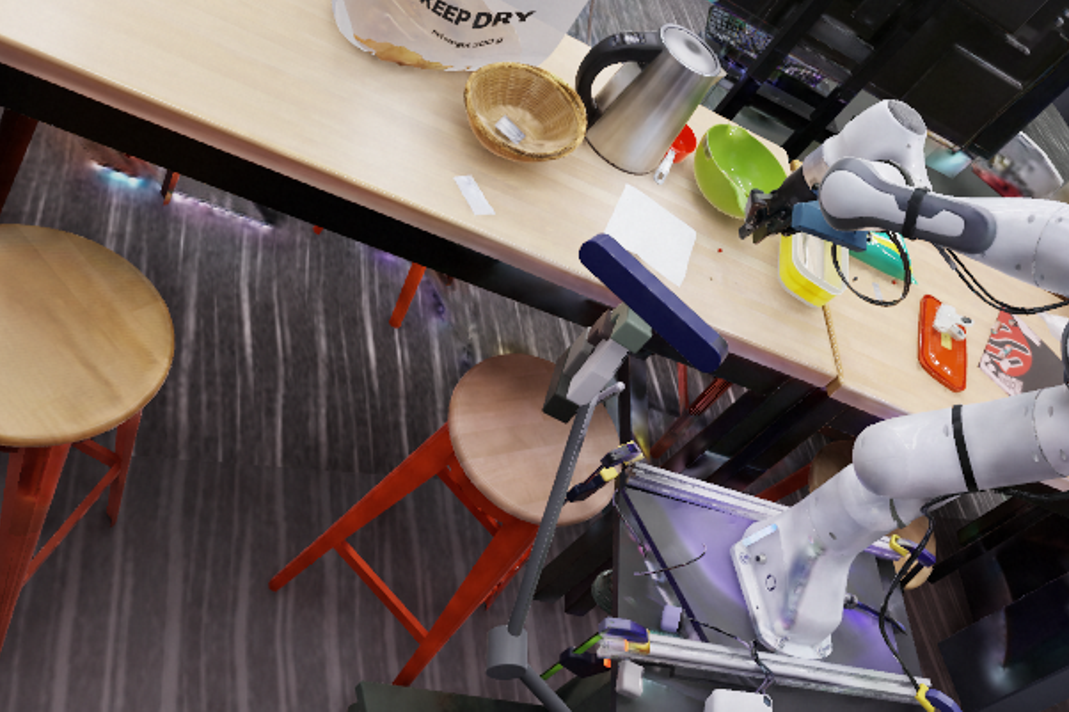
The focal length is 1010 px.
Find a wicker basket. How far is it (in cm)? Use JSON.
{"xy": [542, 118], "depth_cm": 158.0}
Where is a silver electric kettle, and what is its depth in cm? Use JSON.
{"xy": [656, 57], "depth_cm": 157.5}
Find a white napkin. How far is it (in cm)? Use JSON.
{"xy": [665, 244], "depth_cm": 163.0}
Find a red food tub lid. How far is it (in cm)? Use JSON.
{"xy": [931, 350], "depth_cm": 190.5}
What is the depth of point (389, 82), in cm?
147.5
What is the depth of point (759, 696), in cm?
131.9
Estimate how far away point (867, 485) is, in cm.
132.0
